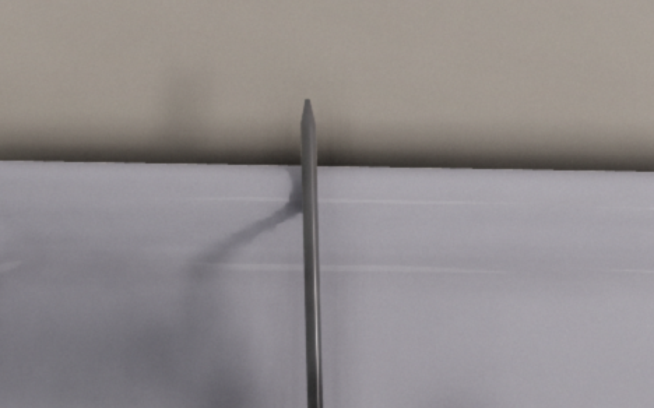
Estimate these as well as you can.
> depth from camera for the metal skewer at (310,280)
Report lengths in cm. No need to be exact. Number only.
13
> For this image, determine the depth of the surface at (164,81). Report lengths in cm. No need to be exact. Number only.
16
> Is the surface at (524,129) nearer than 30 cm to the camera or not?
Yes.
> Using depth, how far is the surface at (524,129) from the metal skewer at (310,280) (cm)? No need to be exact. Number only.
5
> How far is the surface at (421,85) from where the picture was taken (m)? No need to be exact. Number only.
0.16
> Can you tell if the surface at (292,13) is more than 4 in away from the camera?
Yes.
